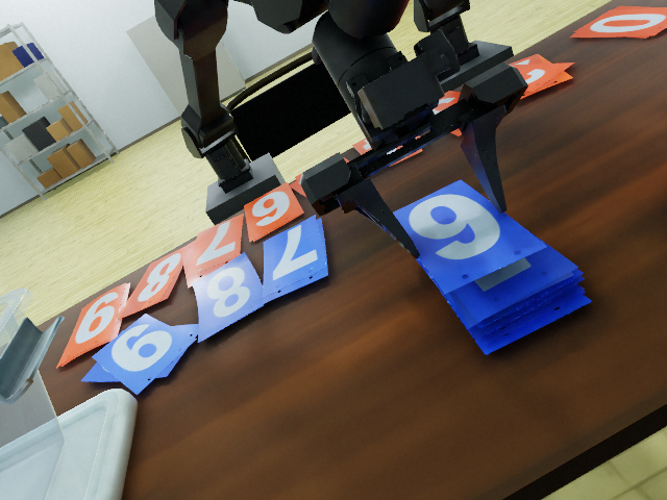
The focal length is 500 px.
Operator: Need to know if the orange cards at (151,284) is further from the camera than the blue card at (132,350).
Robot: yes
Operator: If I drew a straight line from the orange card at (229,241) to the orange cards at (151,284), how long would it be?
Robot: 129 mm
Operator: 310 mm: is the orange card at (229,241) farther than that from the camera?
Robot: yes
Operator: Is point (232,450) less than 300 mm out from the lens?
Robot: no
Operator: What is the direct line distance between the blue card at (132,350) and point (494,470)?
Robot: 442 mm
